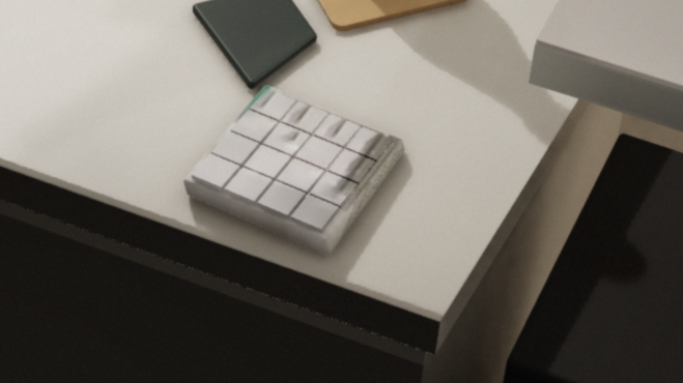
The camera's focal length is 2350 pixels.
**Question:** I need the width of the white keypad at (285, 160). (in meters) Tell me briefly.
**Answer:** The estimated width of the white keypad at (285, 160) is 0.10 meters.

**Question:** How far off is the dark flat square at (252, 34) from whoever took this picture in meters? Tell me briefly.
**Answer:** The z-distance from the camera to the dark flat square at (252, 34) is 1.50 meters.

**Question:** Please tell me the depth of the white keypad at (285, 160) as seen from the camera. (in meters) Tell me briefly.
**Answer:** The z-distance from the camera to the white keypad at (285, 160) is 1.40 meters.

